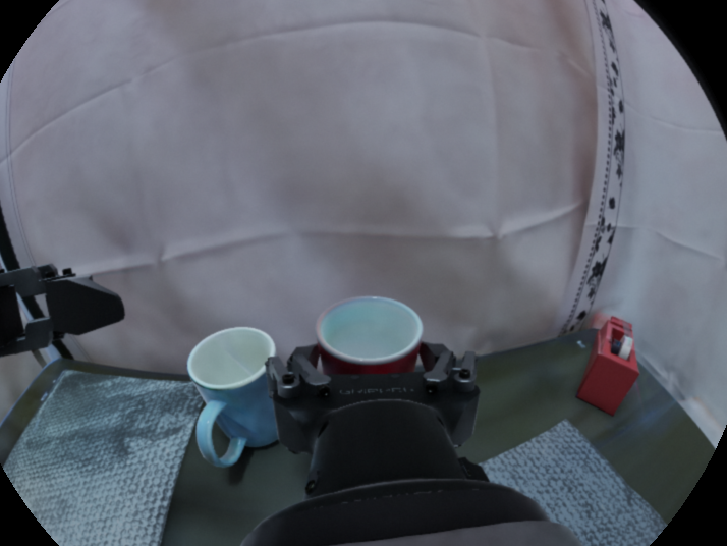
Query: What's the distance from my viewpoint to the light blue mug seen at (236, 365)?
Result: 25.2 cm
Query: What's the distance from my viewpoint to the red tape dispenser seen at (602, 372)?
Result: 21.5 cm
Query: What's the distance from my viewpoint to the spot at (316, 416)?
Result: 9.4 cm
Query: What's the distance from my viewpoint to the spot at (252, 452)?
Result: 21.2 cm
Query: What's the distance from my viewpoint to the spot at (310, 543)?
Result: 2.5 cm
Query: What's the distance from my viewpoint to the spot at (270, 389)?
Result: 14.7 cm
